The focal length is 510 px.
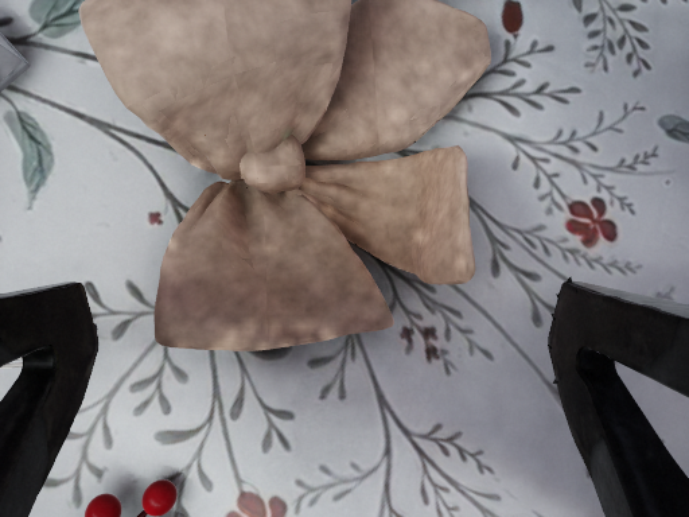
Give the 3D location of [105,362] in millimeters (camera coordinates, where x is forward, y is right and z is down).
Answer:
(137, -64, 28)

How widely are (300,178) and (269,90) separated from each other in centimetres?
2.3

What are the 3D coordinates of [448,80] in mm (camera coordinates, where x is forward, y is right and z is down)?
(134, 27, -47)

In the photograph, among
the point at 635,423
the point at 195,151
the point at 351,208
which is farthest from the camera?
the point at 351,208

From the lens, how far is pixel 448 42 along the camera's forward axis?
0.426 feet

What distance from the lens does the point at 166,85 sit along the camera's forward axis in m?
0.10

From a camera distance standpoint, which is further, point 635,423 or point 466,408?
point 466,408

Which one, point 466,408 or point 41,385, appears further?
point 466,408

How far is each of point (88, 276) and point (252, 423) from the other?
6.0 centimetres

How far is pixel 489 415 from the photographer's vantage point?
5.49 inches

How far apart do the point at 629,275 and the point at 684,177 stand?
3.3 cm

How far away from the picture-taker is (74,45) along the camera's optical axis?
0.14 m

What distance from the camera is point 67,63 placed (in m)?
0.14

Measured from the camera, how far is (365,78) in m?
0.13

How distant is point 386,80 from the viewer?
0.13 m

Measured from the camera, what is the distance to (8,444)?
80 mm

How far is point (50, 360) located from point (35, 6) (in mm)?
108
